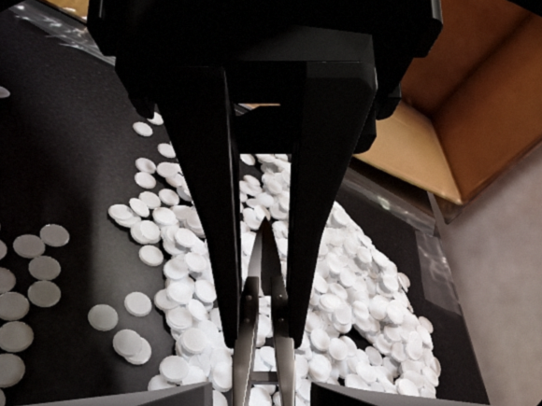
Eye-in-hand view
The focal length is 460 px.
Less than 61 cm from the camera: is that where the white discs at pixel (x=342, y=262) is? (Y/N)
Y

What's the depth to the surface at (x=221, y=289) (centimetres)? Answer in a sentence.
The z-distance from the camera to the surface at (x=221, y=289) is 12.8 cm.

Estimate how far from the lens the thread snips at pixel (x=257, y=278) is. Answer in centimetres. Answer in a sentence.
The camera is separated from the thread snips at pixel (x=257, y=278) by 14.8 cm.

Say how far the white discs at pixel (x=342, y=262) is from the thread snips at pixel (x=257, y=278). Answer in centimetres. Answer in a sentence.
The vector from the white discs at pixel (x=342, y=262) to the thread snips at pixel (x=257, y=278) has a length of 21.9 cm.

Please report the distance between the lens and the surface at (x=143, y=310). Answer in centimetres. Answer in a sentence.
Relative to the camera, the surface at (x=143, y=310) sits at a depth of 26.2 cm.

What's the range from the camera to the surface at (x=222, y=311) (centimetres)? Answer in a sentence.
The camera sees the surface at (x=222, y=311) at a depth of 12.9 cm.

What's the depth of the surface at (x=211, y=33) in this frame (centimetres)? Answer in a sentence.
From the viewpoint of this photo, the surface at (x=211, y=33) is 12.8 cm away.

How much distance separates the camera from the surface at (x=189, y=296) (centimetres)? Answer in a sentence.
The surface at (x=189, y=296) is at a depth of 27.7 cm.

